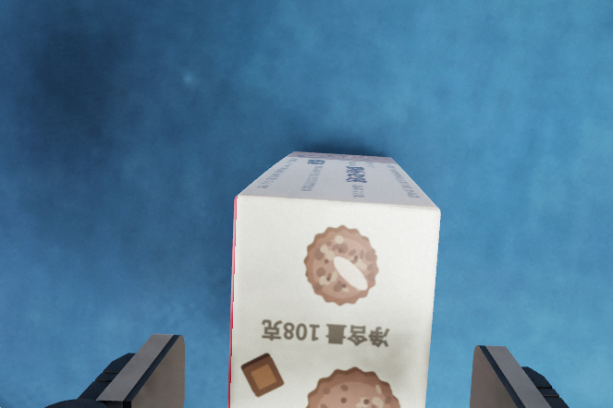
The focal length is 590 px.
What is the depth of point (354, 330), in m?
0.138
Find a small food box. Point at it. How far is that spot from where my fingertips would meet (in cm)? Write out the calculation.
Where the fingertips would meet: pixel (328, 374), depth ≈ 14.8 cm
Small food box: pixel (367, 315), depth ≈ 13.7 cm
Ahead = object depth − fingertip depth = 13.7 − 14.8 = -1.1 cm
Right of the fingertips ≈ 0.9 cm
Down from the fingertips ≈ -1.7 cm
Straight-line distance = √(ahead² + right² + down²) = √((-1.1)² + 0.9² + (-1.7)²) = 2.2 cm
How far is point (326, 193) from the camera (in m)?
0.144
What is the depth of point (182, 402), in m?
0.146
